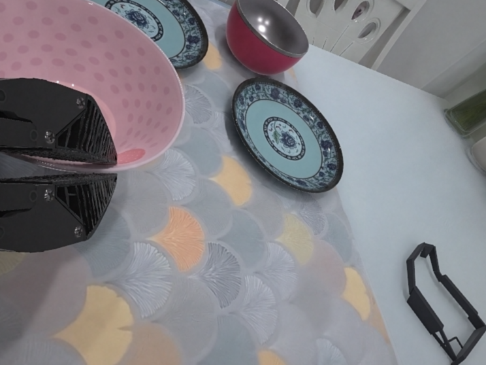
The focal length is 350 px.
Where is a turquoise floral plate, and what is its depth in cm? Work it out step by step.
Position in the image: (290, 128)
Endpoints: (238, 86), (337, 185)
Size in the image = √((337 − 238)² + (185 − 86)²) = 140 px
Physical size ≈ 17.9 cm
Depth = focal length × physical size / size in the image = 350 × 17.9 / 140 = 44.7 cm
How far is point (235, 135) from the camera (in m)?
0.420
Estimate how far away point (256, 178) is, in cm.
40.1
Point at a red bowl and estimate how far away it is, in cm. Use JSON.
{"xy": [281, 46], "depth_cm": 54.6}
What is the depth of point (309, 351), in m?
0.324
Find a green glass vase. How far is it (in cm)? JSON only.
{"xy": [457, 115], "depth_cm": 87.9}
